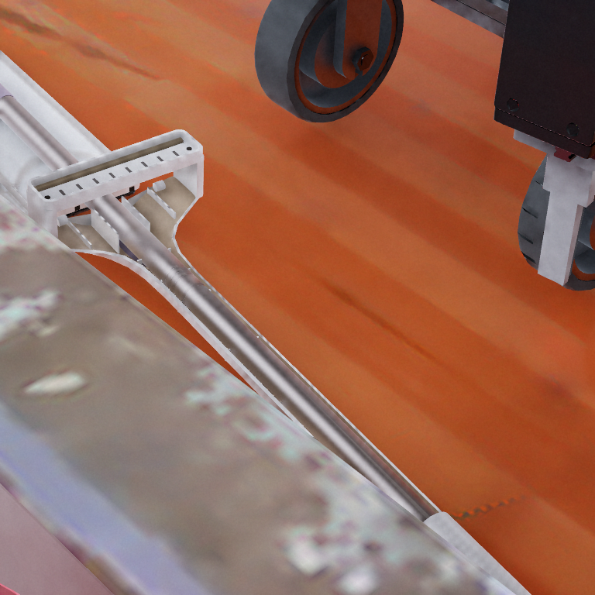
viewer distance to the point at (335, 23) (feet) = 4.0
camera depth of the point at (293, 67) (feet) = 4.0
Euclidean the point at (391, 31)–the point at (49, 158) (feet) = 1.1
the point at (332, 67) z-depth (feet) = 4.1
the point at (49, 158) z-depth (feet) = 3.9
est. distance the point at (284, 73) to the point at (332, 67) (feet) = 0.2
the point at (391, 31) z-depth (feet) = 4.2
